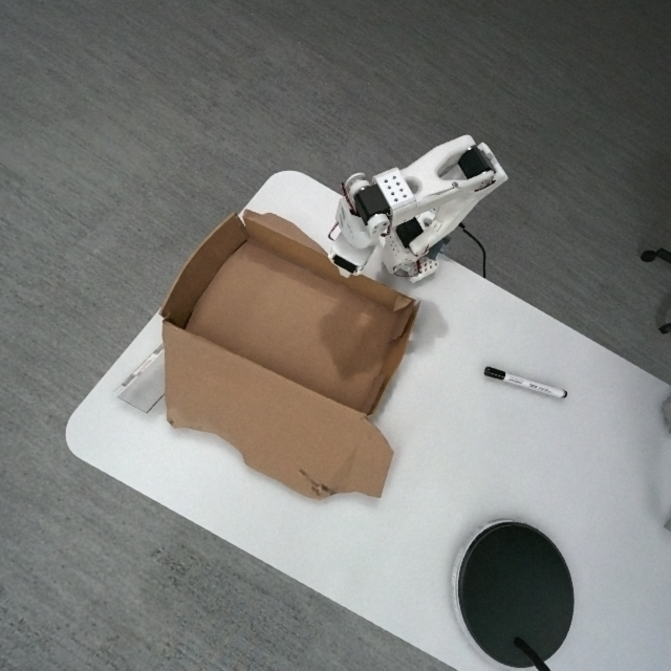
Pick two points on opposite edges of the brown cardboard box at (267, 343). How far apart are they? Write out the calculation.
Actual span ≈ 32.8 cm
Edges: (168, 291), (379, 403)
Span in the image = √((379 − 168)² + (403 − 291)²) = 239 px
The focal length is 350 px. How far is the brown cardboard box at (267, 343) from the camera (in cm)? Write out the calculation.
Depth = focal length × actual span ÷ span in the image = 350 × 32.8 ÷ 239 = 48.0 cm
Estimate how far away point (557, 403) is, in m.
0.59
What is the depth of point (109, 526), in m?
1.05
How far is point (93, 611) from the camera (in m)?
0.99
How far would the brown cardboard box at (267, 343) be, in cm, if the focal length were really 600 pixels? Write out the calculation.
Depth = focal length × actual span ÷ span in the image = 600 × 32.8 ÷ 239 = 82.3 cm
